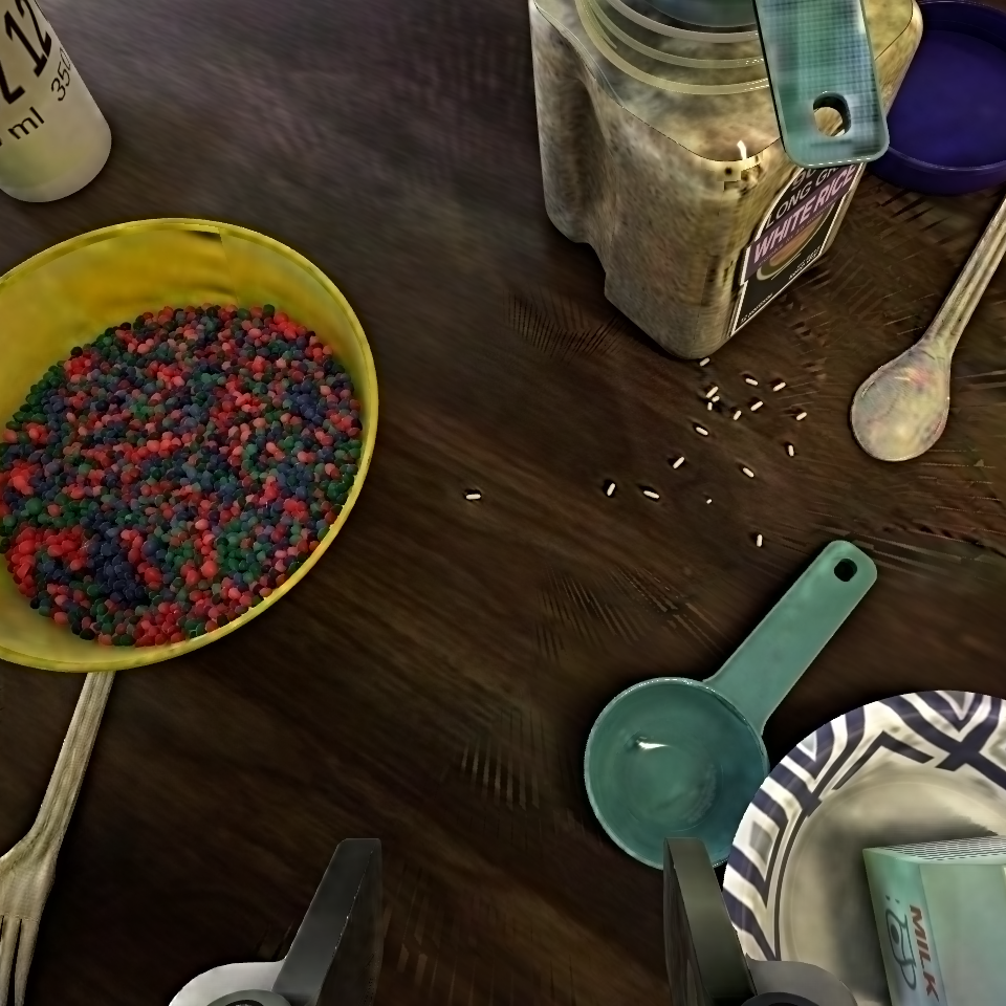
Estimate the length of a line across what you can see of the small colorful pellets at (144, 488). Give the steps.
Real size ≈ 14.6 cm
Edges: (7, 566), (349, 374)
Size in the image = √((349 - 7)² + (566 - 374)²) = 392 px
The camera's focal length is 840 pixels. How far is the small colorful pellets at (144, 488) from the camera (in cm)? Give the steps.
Distance = focal length · real size / size in the image = 840 · 14.6 / 392 = 31.3 cm
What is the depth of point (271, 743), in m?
0.32
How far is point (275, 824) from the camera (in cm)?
31.4
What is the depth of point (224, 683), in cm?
33.2
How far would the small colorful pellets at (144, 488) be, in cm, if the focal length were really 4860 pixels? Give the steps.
Distance = focal length · real size / size in the image = 4860 · 14.6 / 392 = 181.0 cm
